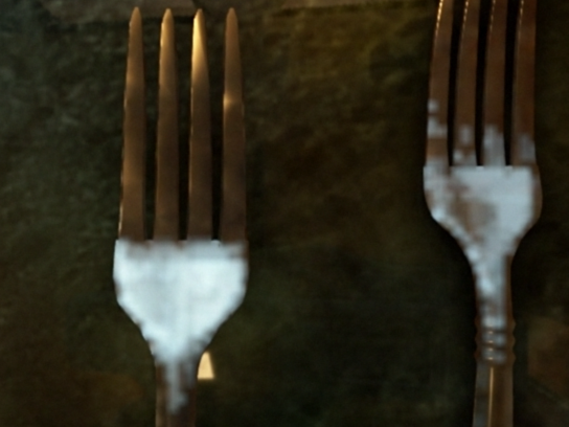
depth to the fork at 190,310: 9.5 centimetres
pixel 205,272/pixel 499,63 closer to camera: pixel 205,272
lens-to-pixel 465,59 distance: 13.8 centimetres
